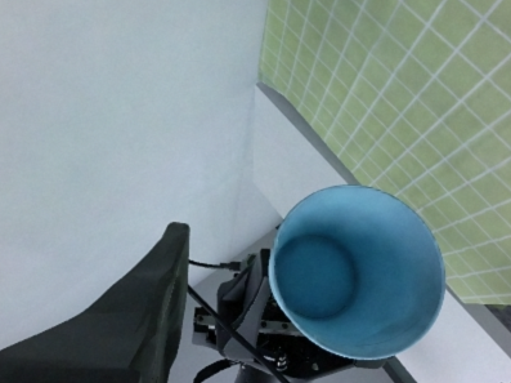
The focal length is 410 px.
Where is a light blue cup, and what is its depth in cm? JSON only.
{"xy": [348, 253], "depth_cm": 25.7}
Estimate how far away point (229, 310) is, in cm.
28.3
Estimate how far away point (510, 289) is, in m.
0.567
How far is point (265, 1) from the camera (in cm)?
67.2
